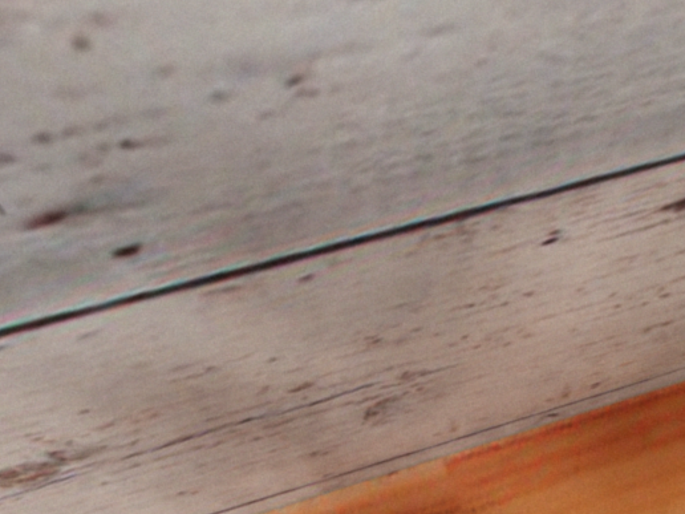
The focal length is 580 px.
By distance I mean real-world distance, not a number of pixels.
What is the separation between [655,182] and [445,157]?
45 millimetres

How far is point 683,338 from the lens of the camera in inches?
6.55

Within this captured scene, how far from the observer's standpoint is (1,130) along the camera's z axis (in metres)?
0.062

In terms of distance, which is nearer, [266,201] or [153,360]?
[266,201]

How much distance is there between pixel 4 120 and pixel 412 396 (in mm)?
110

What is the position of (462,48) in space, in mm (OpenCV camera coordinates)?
(15, -25, 70)

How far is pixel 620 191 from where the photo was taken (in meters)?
0.102

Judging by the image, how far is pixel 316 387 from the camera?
0.126 meters

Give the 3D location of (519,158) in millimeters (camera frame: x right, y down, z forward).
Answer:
(27, -15, 88)

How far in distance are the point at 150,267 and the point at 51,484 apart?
2.91 inches

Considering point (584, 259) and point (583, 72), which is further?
point (584, 259)

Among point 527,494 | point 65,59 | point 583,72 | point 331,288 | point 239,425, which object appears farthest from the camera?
point 527,494

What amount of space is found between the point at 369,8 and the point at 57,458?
0.353 ft

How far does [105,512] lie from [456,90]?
13.5cm

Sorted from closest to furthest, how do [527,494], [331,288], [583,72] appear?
[583,72] → [331,288] → [527,494]

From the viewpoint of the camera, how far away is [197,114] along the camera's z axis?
6.7cm

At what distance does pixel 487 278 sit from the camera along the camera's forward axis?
0.365 ft

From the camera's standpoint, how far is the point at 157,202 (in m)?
0.075

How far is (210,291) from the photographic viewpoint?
91 mm

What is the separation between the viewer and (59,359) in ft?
0.308

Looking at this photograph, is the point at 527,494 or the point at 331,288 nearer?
the point at 331,288

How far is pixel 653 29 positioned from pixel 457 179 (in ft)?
0.105

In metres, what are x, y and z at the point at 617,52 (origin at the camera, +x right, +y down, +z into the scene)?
(0.037, -0.027, 0.077)
